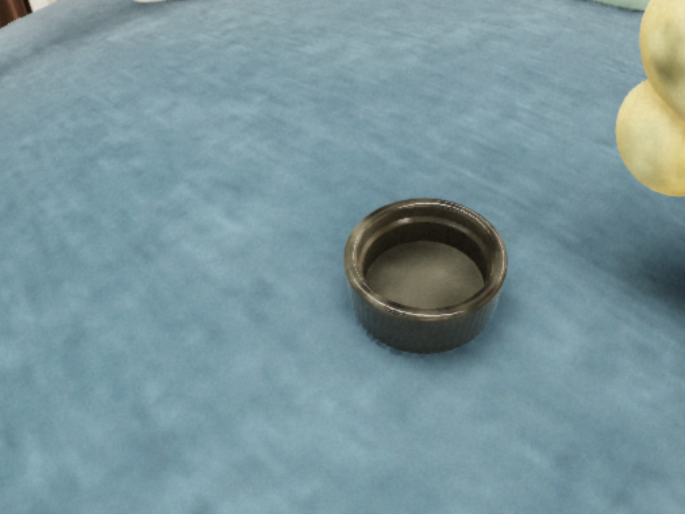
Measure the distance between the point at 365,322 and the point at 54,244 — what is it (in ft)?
0.27

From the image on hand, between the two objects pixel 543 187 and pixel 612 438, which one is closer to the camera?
pixel 612 438

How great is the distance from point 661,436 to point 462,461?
1.34 inches

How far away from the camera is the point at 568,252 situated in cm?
9.6

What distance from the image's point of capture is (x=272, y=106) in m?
0.14

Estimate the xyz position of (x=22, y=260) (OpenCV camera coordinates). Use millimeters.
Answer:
(-80, 2, 109)

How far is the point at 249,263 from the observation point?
4.01 inches

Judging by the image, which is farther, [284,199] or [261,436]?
[284,199]

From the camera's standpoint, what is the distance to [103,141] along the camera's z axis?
14.2cm

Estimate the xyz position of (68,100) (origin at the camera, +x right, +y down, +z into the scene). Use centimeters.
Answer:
(-10.5, -5.9, 16.8)

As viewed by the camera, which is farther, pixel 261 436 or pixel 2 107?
pixel 2 107

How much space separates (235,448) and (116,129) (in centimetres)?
11.5

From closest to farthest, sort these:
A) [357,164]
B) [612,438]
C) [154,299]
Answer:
1. [612,438]
2. [154,299]
3. [357,164]

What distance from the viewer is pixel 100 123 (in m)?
0.15

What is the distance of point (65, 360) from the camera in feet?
0.29

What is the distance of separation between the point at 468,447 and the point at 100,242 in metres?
0.09

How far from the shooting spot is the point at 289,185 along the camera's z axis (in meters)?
0.12

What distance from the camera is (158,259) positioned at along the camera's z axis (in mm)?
105

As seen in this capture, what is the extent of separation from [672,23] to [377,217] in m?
0.06

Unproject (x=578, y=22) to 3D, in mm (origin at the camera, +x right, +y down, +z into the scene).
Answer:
(99, -96, 178)

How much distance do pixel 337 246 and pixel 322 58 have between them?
90mm

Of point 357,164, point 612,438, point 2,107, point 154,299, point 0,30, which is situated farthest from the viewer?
point 0,30

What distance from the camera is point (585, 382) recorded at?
77mm
